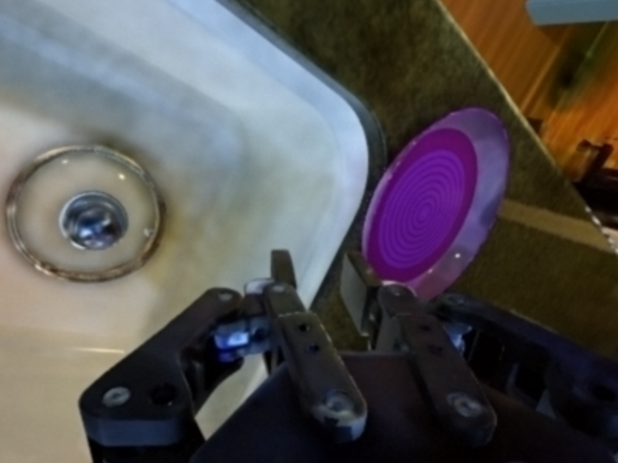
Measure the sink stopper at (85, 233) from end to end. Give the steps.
Physical span: about 15.4 cm
Endpoints: (85, 144), (85, 283)
Span in the image = 283 - 144 = 139 px
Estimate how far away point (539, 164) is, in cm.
42.7
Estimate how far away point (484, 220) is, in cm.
38.8
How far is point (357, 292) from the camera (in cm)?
14.6
